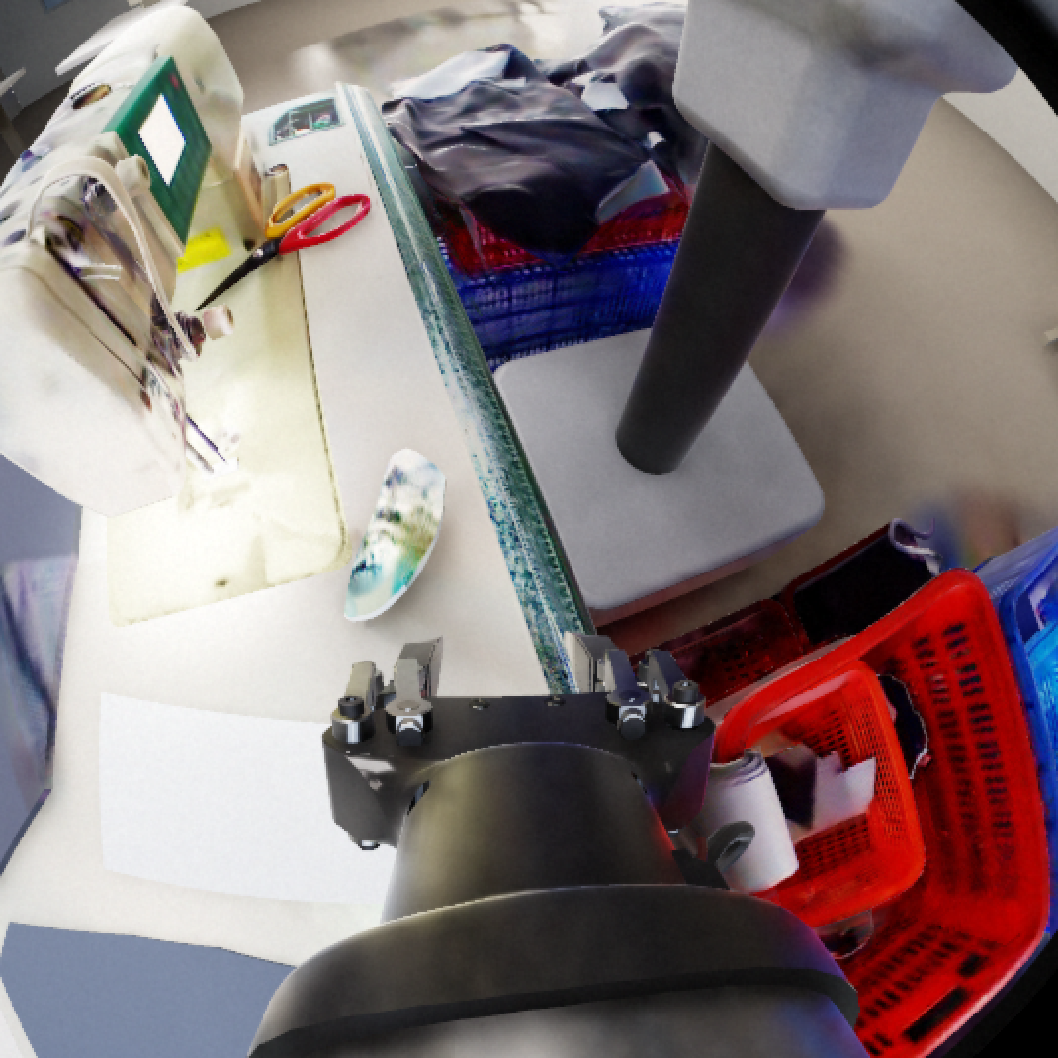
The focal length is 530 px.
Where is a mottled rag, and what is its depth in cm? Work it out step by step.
Location: (416, 517)
Endpoints: (373, 616), (427, 458)
Apparent size = √((427 − 373)² + (616 − 458)²) = 167 px
Real size ≈ 9.1 cm
Distance = focal length × real size ÷ apparent size = 530 × 9.1 ÷ 167 = 28.9 cm
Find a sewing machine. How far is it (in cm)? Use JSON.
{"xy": [36, 303], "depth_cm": 13.3}
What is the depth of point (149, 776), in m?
0.253
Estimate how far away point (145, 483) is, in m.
0.230
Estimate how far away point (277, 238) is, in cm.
43.8
